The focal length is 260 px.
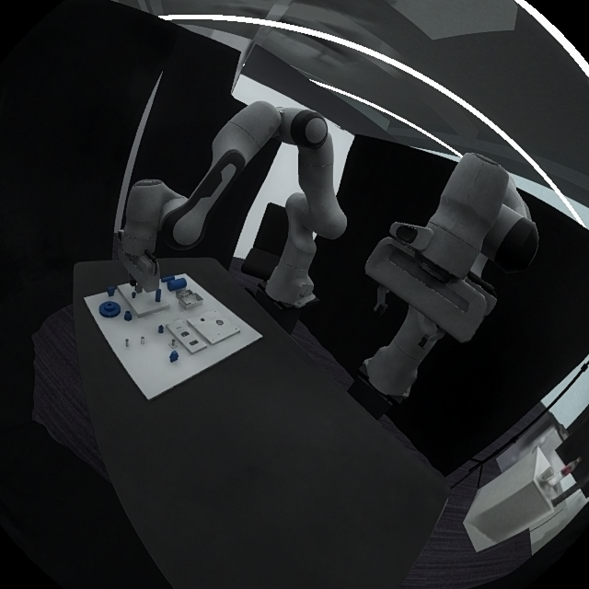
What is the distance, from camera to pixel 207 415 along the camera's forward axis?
1.501 feet

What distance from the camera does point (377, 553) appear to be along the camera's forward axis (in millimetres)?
281

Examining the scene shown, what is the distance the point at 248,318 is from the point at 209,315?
0.131 m

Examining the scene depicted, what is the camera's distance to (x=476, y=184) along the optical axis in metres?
0.248

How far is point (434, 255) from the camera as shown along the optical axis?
0.301 meters

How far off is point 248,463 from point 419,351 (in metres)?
0.509

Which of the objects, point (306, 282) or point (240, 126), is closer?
point (240, 126)

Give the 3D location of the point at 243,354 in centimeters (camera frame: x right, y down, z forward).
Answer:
(-13.4, 15.8, 65.2)

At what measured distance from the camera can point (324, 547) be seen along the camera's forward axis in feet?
0.934

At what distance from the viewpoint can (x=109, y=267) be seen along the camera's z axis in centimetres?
72.4

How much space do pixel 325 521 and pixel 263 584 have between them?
0.166m

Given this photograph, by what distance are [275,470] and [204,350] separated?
13.12 inches

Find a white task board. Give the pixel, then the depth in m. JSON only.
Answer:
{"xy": [205, 317], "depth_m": 0.695}

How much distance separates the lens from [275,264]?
6.642 feet

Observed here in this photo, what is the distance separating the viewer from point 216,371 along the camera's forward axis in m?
0.569

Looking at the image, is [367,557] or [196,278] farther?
[196,278]

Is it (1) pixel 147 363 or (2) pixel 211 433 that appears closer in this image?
(2) pixel 211 433

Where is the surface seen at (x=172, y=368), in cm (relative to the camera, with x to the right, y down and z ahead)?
(-27.0, 16.4, 51.2)
